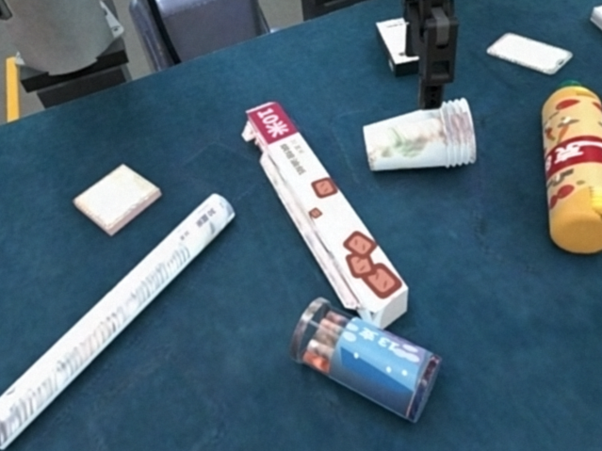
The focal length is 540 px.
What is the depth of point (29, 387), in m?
0.470
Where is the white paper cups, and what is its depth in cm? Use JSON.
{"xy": [438, 144], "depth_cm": 57.8}
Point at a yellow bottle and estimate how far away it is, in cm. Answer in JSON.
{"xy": [566, 137], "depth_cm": 55.2}
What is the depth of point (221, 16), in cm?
100.1
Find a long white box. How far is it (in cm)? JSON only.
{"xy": [339, 255], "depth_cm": 51.0}
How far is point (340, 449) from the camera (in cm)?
43.1
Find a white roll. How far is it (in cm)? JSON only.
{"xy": [62, 353], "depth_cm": 48.8}
